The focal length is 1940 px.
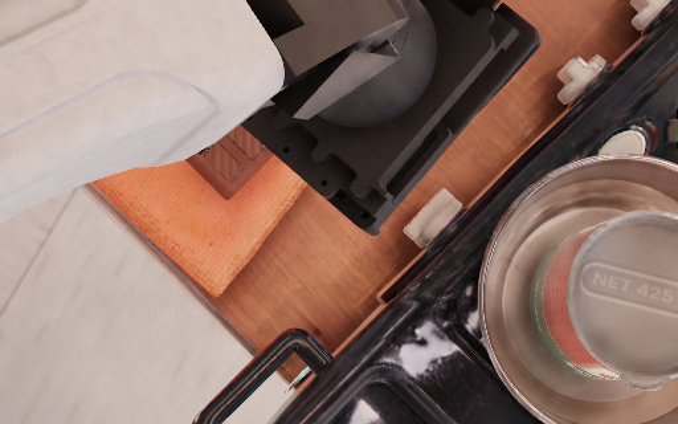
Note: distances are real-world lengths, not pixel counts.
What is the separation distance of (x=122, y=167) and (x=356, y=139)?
0.623 ft

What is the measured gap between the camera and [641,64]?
84.4 centimetres

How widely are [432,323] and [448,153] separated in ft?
0.300

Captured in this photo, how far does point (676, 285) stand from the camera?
29.65 inches

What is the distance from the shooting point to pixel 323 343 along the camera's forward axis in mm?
865

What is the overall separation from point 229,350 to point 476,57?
892 millimetres

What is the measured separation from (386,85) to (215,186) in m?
0.189

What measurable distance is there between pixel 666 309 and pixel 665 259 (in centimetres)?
2.0

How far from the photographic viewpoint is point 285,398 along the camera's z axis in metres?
1.577

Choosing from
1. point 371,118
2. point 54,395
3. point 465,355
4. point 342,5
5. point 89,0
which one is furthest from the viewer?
point 54,395

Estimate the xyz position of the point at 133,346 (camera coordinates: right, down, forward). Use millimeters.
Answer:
(-166, 109, 1570)

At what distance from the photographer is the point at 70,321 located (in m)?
1.567

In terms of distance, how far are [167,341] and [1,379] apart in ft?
0.445

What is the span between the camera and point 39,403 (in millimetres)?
1560

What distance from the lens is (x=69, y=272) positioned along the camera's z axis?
1.570 meters

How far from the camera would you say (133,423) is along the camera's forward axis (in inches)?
61.62

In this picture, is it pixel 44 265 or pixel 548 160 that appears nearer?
pixel 548 160

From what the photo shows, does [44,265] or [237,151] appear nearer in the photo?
[237,151]

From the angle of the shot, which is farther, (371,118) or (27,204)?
(371,118)

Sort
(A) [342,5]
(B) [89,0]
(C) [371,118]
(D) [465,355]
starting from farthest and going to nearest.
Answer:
(D) [465,355]
(C) [371,118]
(A) [342,5]
(B) [89,0]

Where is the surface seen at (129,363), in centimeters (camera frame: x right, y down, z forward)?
(-16.9, 12.2, 156.8)

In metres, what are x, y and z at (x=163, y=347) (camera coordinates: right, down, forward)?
(-0.142, 0.110, 1.572)

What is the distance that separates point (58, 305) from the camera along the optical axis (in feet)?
5.142
